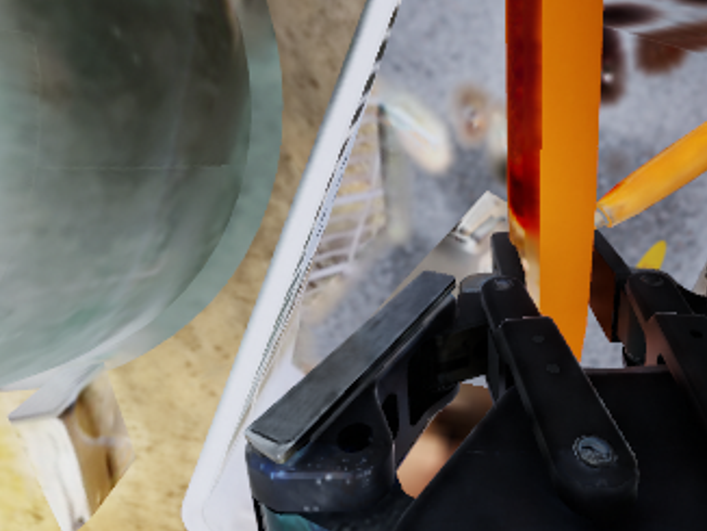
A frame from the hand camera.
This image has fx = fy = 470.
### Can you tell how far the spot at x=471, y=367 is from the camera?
Approx. 0.122 m

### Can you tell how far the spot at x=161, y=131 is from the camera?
Approx. 0.342 m

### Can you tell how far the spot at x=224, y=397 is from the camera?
Approx. 0.257 m

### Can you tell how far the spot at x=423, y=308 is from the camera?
Approx. 0.109 m

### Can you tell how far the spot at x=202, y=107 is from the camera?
Approx. 0.368 m

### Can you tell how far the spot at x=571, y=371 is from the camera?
Approx. 0.082 m

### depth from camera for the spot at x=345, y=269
Approx. 0.391 m

